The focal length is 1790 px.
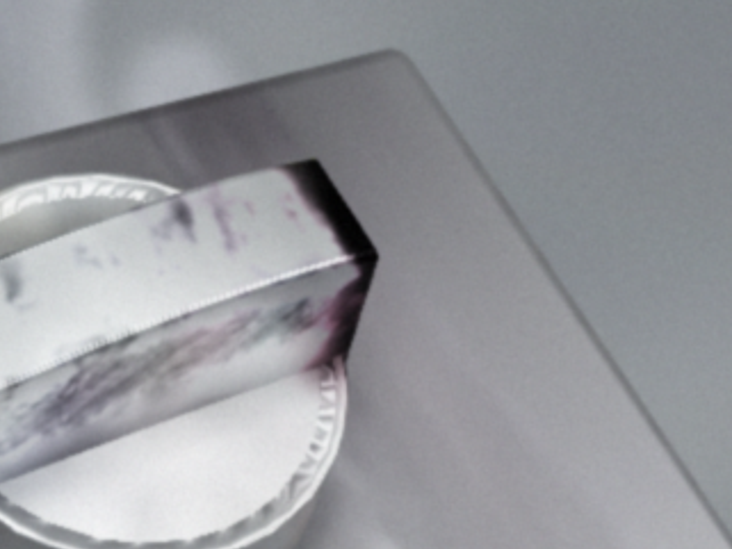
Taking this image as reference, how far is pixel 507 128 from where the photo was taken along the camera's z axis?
4.379 ft

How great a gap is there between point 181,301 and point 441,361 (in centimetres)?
5.8

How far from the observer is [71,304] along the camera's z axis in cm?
16.8

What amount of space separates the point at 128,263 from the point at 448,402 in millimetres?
59

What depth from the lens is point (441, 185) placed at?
9.41 inches

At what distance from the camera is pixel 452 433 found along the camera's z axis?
0.709ft

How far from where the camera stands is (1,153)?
0.718 ft

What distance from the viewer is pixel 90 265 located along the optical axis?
6.73 inches

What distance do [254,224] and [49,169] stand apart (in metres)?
0.05

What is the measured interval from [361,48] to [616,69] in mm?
189

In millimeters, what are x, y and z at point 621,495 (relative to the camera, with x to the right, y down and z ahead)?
(31, 27, 219)

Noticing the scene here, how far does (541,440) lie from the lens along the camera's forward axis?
22.0 cm

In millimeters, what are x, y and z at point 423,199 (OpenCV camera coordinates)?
(7, -10, 237)

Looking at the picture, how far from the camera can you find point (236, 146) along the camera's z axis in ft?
0.76

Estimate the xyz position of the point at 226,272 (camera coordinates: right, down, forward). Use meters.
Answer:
(-0.014, 0.000, 0.175)

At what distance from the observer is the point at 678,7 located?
54.91 inches
